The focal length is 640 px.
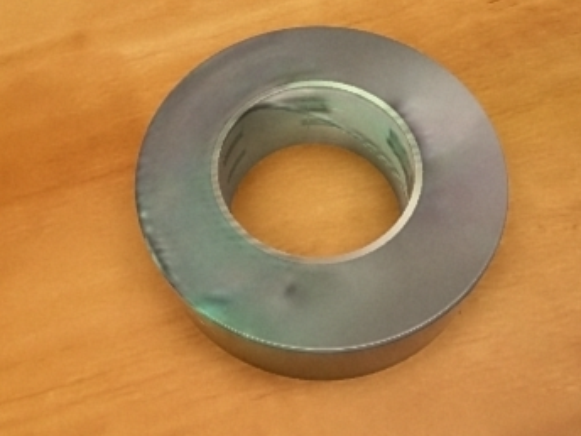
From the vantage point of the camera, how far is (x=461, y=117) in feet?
0.84

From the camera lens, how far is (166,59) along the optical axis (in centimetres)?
32.9

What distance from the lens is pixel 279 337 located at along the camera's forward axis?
22.1 cm

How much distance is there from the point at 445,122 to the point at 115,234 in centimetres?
15.0

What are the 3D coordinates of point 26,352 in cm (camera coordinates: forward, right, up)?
(26.7, -11.1, -5.6)

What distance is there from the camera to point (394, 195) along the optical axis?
0.29 meters

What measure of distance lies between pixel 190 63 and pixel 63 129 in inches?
2.91

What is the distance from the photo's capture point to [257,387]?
261 mm

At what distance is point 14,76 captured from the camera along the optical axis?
327 mm

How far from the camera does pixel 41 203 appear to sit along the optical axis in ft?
0.97

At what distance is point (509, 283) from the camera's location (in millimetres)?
277

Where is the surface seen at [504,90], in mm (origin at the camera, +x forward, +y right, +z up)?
(316, 101, 63)

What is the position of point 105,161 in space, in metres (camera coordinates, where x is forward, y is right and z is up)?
(0.304, -0.091, 0.028)

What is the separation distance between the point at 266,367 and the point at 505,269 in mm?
107

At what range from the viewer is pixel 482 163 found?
246 millimetres
